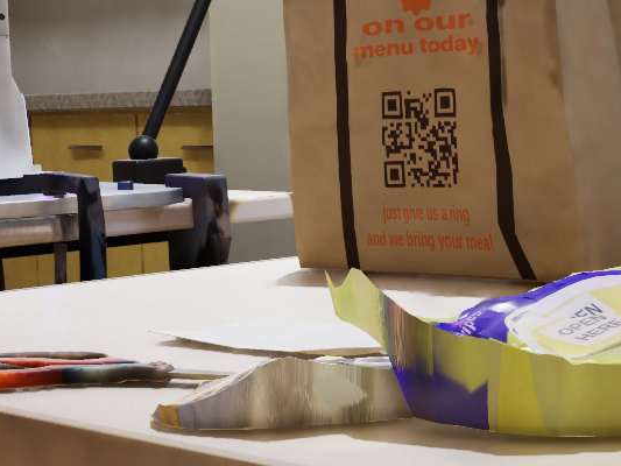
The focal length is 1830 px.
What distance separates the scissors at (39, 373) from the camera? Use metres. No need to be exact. 0.9 m
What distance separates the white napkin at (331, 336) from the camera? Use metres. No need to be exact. 1.1 m
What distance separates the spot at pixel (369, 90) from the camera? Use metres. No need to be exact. 1.4 m
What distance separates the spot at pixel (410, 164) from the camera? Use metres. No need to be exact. 1.4 m
